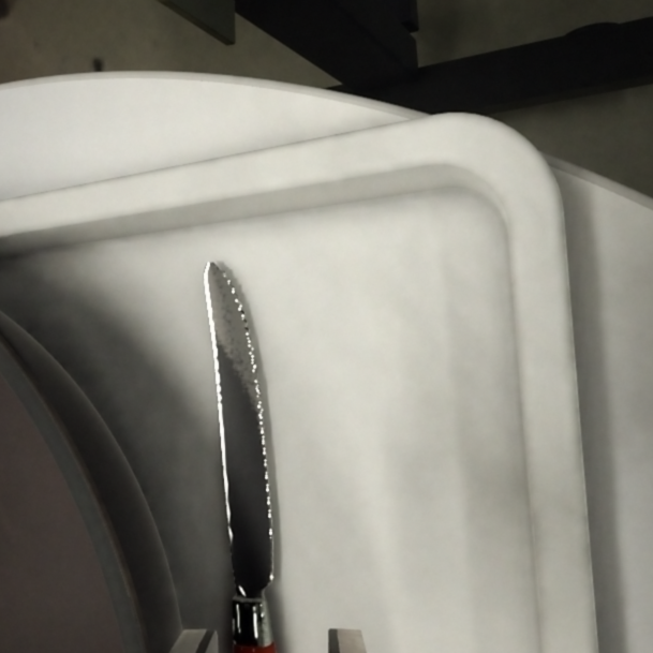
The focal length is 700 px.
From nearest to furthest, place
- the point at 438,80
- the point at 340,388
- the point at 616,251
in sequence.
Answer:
1. the point at 616,251
2. the point at 340,388
3. the point at 438,80

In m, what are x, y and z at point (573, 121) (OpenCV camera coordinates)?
(0.305, -0.254, 0.871)

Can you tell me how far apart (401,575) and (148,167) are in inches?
6.33

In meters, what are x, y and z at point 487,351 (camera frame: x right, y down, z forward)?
(0.046, 0.007, 0.201)

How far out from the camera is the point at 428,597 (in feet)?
0.698

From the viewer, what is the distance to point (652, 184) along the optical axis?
84.3cm

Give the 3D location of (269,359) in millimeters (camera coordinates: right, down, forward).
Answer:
(-18, 11, 228)

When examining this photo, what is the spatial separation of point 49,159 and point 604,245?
19.9cm

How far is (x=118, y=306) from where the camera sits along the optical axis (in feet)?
0.821

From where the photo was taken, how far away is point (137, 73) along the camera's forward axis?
24.7 centimetres

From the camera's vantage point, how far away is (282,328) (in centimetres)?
22.6

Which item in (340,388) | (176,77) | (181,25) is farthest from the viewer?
(181,25)

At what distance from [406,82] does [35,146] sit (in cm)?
63.7

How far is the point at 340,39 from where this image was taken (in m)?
0.670

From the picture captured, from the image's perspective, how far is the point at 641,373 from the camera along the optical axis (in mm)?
191

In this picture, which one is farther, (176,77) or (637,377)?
(176,77)

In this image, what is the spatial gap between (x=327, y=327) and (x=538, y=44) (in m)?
0.682

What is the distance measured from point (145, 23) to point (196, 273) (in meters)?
1.014

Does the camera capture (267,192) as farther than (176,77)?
No

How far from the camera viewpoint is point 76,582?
26.1cm

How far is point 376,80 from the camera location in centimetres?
81.3

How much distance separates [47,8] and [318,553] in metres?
1.226

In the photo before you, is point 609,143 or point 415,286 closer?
point 415,286
